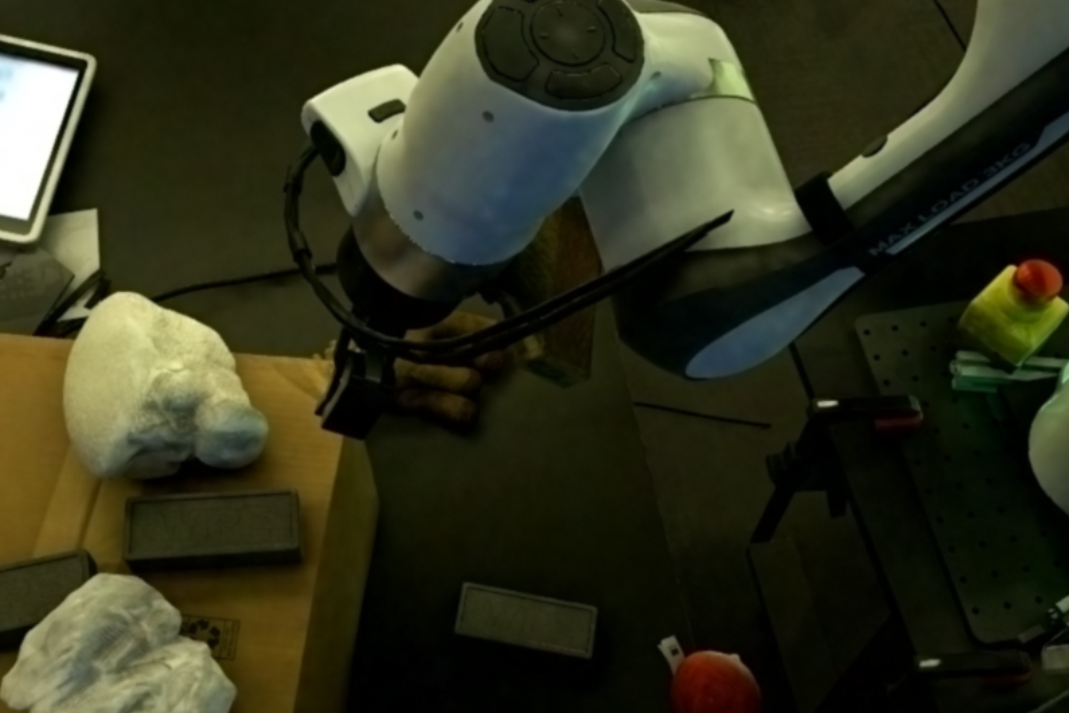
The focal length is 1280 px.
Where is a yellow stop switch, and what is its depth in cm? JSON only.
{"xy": [1002, 310], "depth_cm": 107.2}
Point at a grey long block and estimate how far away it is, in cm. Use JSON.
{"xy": [525, 628], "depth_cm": 115.5}
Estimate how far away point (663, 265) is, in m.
0.569
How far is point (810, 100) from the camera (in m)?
2.495
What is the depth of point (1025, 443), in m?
1.059
